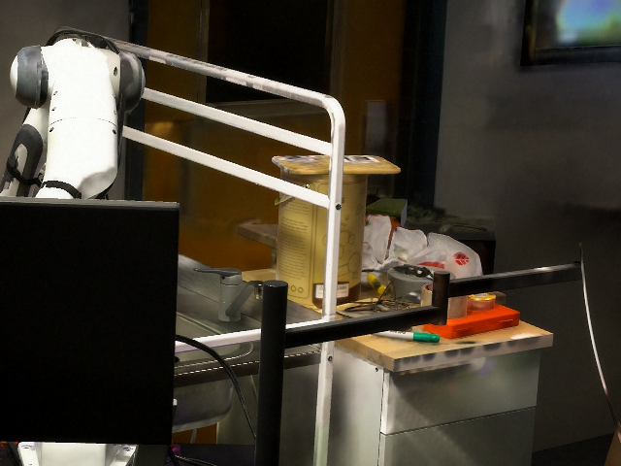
When pixel 418,318 and the orange case at 489,317 are compared by distance to the camera, the closer is pixel 418,318.
The estimated depth of the wooden board at 297,162 from the camera is 3.5 m.
The orange case at 489,317 and the wooden board at 297,162 sit about 0.5 m from each other.
Looking at pixel 78,355 and pixel 187,354, what sits nearer the lens is pixel 78,355.
